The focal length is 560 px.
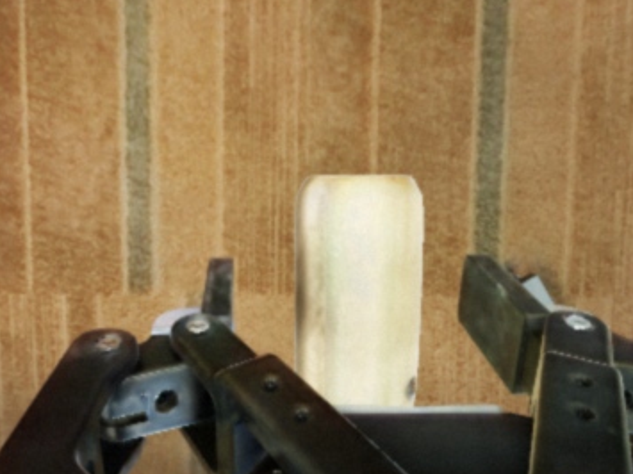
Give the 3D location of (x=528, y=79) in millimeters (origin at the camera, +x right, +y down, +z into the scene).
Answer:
(352, -270, 1008)

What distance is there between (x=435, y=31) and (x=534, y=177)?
0.303 m

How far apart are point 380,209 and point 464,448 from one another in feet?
0.226

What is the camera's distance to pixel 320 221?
0.152m

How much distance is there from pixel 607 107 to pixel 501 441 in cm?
107.2

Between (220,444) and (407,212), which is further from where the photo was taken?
(407,212)

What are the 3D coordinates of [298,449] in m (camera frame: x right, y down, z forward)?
(-0.003, 0.031, 0.082)

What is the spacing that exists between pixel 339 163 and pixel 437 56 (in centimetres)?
24.3

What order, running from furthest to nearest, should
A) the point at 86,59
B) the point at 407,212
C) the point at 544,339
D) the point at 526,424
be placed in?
the point at 86,59 > the point at 407,212 > the point at 544,339 > the point at 526,424

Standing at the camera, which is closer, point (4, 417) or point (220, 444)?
point (220, 444)

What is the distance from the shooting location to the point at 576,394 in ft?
0.323

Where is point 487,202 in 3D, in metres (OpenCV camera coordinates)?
(0.289, -0.062, 1.025)

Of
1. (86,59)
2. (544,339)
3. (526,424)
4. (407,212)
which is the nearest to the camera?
(526,424)

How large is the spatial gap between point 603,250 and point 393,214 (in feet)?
3.372

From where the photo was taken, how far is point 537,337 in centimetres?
13.5

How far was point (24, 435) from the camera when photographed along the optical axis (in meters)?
0.084

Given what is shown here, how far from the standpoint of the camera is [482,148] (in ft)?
3.321

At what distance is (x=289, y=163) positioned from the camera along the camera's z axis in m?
0.968

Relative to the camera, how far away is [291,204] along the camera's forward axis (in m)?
0.978

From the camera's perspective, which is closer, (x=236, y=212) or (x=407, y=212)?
(x=407, y=212)

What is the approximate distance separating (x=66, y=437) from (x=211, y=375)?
0.092 feet

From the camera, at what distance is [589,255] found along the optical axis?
41.83 inches

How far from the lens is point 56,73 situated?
892mm
